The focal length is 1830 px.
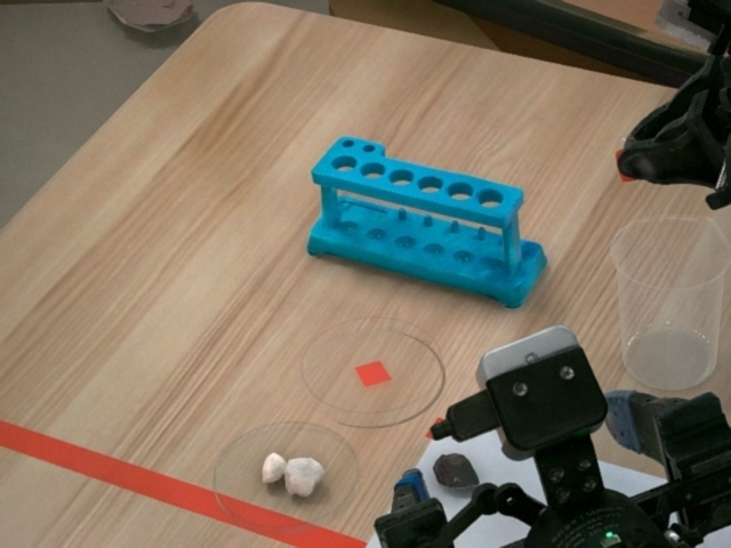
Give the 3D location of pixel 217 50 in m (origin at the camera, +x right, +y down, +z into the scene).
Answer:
(-0.125, -0.189, 1.545)

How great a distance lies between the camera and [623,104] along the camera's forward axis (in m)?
1.449

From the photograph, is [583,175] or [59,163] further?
[59,163]

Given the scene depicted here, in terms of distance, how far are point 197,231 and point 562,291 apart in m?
0.278

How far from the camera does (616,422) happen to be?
84.9cm

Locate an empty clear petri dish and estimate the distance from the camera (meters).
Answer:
(408, 360), 1.230 meters

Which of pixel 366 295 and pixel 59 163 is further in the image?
pixel 59 163

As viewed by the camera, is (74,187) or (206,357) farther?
(74,187)

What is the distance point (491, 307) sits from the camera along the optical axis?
1270 mm

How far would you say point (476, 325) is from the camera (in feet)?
4.121

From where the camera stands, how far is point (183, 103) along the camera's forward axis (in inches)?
58.57

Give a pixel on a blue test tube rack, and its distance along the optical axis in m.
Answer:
(455, 258), 1.291 m

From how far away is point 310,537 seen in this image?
1116 mm

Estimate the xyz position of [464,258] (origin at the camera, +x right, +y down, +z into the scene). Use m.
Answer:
(0.070, -0.011, 1.293)

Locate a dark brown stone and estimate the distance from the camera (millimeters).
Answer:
(451, 465), 1131 millimeters

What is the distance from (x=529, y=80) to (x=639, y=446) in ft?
2.233

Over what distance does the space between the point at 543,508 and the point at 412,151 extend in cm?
68.9

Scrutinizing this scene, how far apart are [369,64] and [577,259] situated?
1.001 ft

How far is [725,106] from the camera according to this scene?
3.414ft

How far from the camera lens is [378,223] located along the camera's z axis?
132.4 cm
